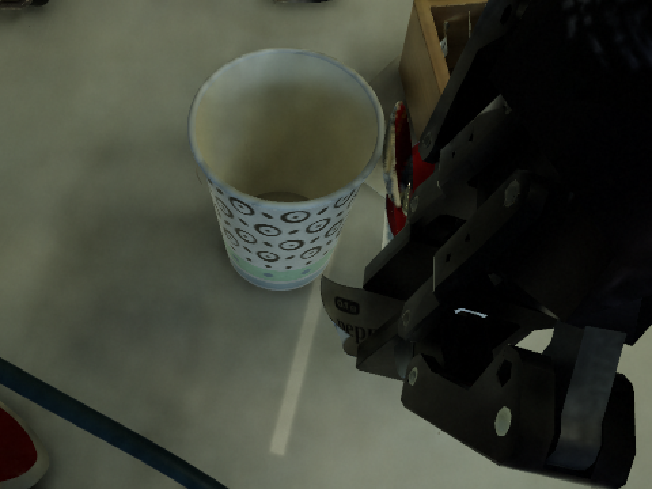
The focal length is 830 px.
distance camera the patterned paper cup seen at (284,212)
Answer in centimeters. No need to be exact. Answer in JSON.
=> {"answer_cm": 36}
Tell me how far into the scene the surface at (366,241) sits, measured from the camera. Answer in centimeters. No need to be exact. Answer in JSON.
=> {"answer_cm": 47}
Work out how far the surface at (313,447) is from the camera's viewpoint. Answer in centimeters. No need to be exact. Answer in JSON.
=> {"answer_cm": 41}
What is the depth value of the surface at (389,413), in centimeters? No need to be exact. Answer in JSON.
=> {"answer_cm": 43}
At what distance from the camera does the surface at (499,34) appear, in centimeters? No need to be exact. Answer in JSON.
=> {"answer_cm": 21}
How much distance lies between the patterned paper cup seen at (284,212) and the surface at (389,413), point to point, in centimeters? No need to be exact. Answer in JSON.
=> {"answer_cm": 13}
